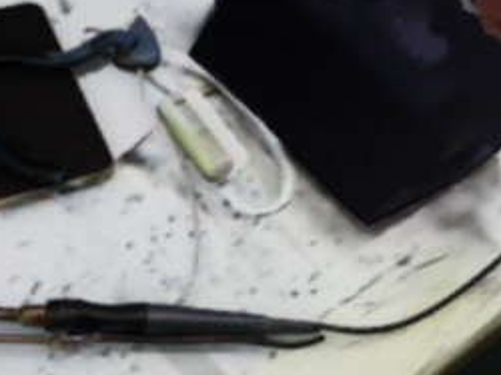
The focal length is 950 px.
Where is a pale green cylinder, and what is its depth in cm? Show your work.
Position in the image: (201, 147)
Endpoints: (163, 96), (224, 178)
Size in pixels = sqrt((224 - 163)^2 + (178 - 96)^2) = 102 px
Actual size: about 6.7 cm
Depth = focal length * actual size / size in pixels = 950 * 6.7 / 102 = 62.4 cm
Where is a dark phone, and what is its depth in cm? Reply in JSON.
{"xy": [37, 97], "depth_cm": 60.2}
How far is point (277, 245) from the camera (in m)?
0.575
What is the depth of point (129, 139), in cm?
60.7
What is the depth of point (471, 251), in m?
0.593
